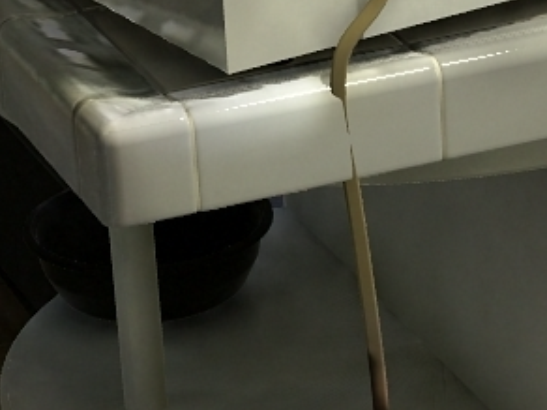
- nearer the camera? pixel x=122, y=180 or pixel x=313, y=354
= pixel x=122, y=180
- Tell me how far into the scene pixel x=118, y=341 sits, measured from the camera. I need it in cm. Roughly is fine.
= 255
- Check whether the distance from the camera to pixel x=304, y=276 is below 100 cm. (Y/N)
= N.
